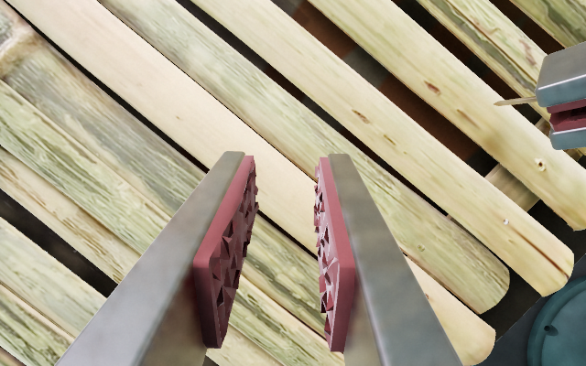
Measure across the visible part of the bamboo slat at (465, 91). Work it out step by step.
Actual span ≈ 2.7 cm
Endpoints: (444, 117), (478, 77)
Span in the image = √((478 - 444)² + (117 - 77)²) = 52 px
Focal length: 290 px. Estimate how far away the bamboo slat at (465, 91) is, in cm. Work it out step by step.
Depth = focal length × actual span / span in the image = 290 × 2.7 / 52 = 15.1 cm
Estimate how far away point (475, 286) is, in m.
0.17
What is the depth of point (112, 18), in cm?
14.9
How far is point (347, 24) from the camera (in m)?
0.15
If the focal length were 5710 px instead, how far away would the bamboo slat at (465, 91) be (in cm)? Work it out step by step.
Depth = focal length × actual span / span in the image = 5710 × 2.7 / 52 = 296.5 cm
